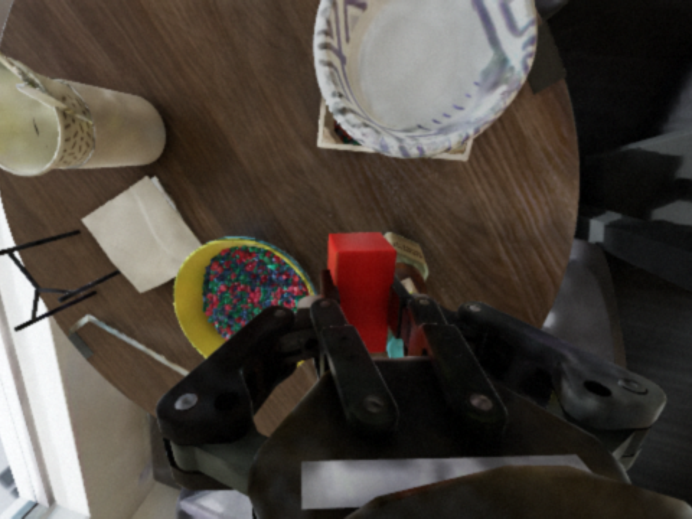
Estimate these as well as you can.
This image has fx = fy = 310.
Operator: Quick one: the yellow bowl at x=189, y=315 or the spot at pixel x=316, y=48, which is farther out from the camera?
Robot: the yellow bowl at x=189, y=315
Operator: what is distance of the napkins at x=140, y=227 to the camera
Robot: 38.1 centimetres
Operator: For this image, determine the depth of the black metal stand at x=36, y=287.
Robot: 33.7 centimetres
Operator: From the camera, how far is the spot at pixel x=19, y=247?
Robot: 33.5 centimetres
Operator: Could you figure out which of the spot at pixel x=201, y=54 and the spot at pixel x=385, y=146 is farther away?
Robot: the spot at pixel x=201, y=54
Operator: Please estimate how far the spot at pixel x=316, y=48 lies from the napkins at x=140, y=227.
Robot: 32.1 centimetres
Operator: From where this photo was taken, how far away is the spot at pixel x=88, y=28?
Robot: 32.3 centimetres
